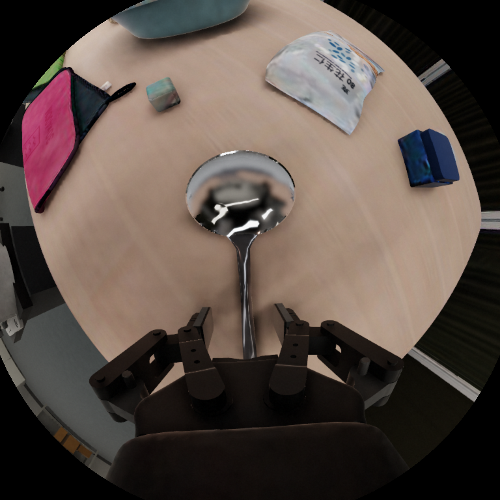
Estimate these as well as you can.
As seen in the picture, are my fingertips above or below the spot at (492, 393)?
Above.

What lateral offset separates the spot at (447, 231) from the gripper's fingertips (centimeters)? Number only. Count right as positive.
30.3

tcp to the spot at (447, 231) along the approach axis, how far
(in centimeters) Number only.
1.2

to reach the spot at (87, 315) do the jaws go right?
No.

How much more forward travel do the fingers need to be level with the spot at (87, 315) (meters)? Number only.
0.014

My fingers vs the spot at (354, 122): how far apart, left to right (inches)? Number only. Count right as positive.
4.5

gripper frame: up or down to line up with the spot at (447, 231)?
up

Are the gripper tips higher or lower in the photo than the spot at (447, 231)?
Lower.

